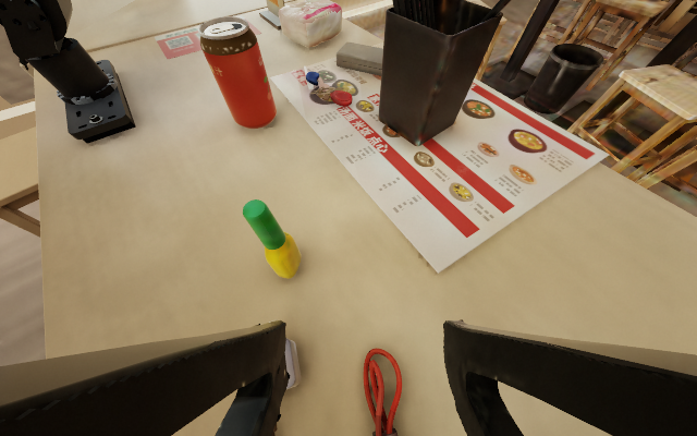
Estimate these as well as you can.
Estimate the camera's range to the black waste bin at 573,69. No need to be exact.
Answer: ~1.33 m
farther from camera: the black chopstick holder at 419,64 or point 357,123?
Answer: point 357,123
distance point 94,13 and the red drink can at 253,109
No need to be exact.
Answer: ~0.65 m
